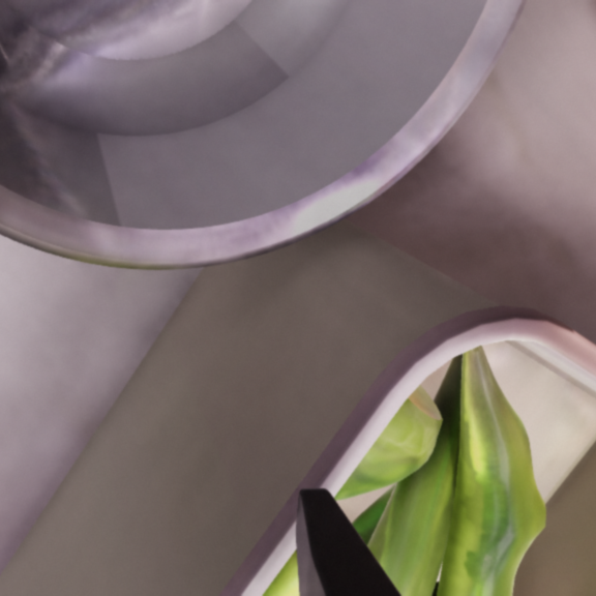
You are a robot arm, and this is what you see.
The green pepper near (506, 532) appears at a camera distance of 332 mm.
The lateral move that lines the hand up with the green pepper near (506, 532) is 121 mm right.
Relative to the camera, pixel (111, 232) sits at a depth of 232 mm.
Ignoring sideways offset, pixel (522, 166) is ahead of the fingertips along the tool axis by 219 mm.
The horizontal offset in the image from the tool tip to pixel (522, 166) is 131 mm right.
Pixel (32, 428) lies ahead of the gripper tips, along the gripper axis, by 150 mm.
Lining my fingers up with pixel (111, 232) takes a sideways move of 14 mm left.
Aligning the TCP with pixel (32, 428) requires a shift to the left.
